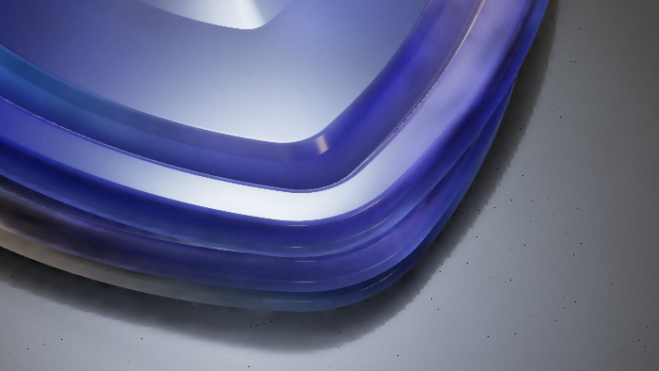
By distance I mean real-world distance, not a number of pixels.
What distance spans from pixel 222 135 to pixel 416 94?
0.166 ft

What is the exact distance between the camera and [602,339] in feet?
1.075

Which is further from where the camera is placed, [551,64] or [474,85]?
[551,64]

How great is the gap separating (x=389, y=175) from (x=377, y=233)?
1.3 centimetres

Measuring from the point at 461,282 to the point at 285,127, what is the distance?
0.058 meters

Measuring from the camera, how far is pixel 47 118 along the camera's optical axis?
324 mm

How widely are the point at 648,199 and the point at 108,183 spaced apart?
0.139 metres

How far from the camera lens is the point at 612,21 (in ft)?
1.240

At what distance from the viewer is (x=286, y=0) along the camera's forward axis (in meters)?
0.340

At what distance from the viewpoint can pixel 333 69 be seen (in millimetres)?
330

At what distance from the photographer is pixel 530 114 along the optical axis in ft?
1.182

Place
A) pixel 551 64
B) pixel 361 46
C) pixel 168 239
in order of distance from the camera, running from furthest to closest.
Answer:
pixel 551 64, pixel 361 46, pixel 168 239

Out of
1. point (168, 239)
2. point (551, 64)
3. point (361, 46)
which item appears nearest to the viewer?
point (168, 239)

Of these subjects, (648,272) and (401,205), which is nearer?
(401,205)

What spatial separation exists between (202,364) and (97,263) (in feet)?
0.116

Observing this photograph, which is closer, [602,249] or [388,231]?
[388,231]

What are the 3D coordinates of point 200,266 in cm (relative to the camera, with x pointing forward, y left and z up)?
(31.3, 3.0, -1.9)

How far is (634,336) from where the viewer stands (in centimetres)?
32.9

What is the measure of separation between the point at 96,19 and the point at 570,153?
127 mm

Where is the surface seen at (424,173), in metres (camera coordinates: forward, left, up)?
(0.317, -0.022, 0.003)

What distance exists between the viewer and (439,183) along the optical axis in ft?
1.064

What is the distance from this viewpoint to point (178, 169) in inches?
12.14

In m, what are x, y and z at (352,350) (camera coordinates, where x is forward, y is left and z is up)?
(0.322, -0.005, -0.039)
